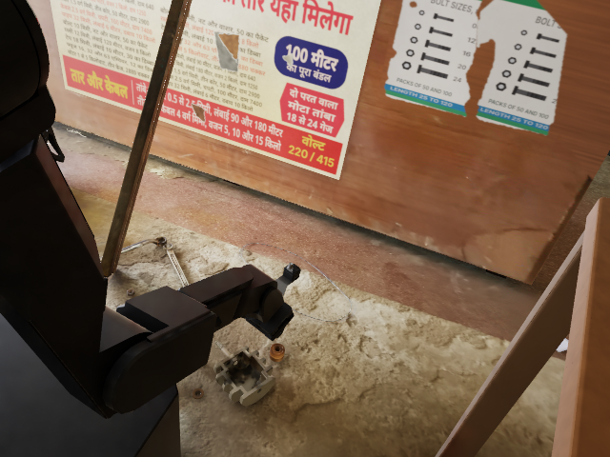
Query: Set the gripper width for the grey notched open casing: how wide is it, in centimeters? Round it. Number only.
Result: 10
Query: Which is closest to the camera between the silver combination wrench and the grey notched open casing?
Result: grey notched open casing
